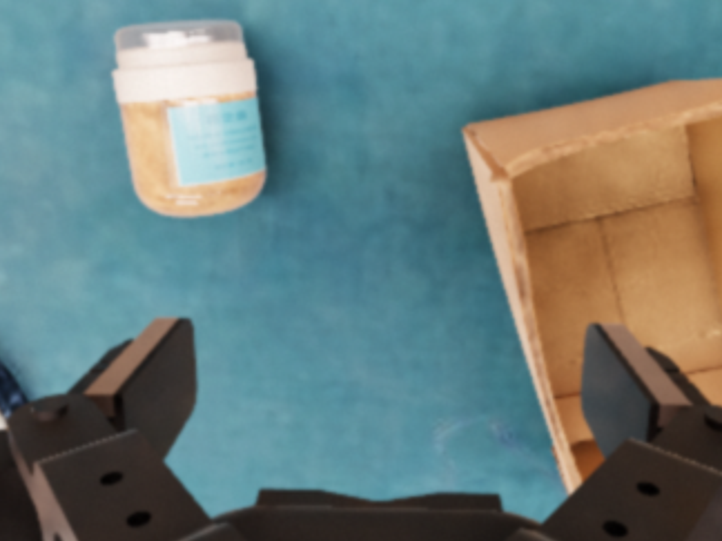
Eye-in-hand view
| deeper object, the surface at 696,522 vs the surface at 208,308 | the surface at 208,308 |
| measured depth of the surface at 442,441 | 453 millimeters |
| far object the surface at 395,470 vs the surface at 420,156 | the surface at 395,470 |
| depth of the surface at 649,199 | 386 millimeters |
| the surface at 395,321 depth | 428 millimeters |
